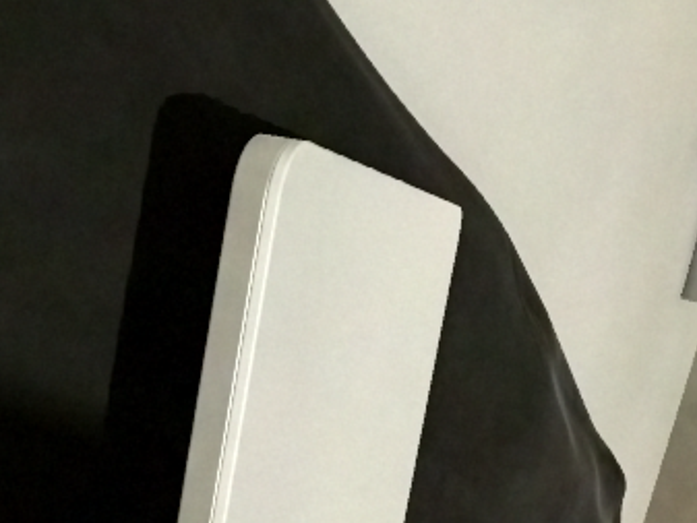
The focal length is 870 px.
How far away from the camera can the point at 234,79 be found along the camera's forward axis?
0.129 m

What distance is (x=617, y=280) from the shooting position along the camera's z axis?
0.449 m

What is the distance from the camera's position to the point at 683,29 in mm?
456

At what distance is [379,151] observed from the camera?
17.1 centimetres

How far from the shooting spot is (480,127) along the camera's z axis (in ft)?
0.848

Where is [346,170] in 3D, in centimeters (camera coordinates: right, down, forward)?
(0.0, -1.0, 9.8)

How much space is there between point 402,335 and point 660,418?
582 mm

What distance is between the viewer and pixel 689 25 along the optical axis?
467mm

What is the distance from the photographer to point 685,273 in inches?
24.60

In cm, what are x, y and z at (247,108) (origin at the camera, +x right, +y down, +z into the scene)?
(-1.6, -2.3, 13.3)

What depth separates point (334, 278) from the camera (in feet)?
0.334
